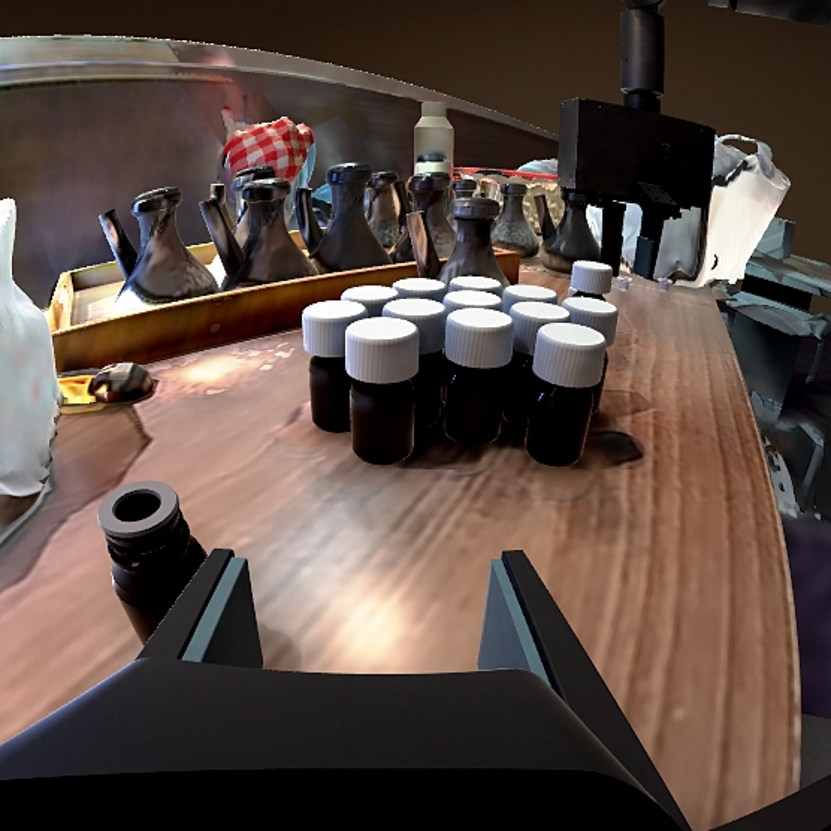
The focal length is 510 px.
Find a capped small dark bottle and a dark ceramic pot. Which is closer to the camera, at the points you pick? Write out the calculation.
Capped small dark bottle: at (559, 410), depth ≈ 18.0 cm
Dark ceramic pot: at (157, 278), depth ≈ 31.6 cm
Compare the depths: 18.0 < 31.6
Answer: capped small dark bottle
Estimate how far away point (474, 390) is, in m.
0.194
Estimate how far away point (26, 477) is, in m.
0.163
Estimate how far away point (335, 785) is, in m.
0.022
